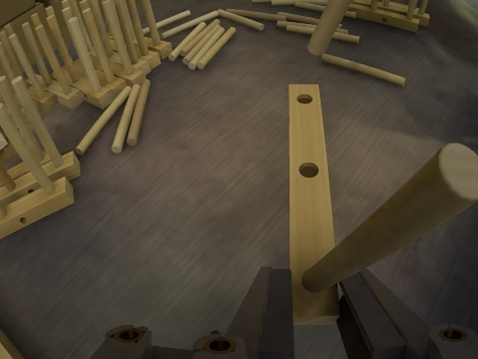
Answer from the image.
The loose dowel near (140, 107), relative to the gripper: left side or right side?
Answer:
Going by the photo, left.
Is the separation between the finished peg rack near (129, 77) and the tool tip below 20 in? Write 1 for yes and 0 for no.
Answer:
1
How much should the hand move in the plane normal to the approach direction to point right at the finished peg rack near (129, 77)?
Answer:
You'd move 177 mm left and 148 mm up.
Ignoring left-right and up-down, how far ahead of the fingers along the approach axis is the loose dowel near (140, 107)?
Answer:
Approx. 165 mm.
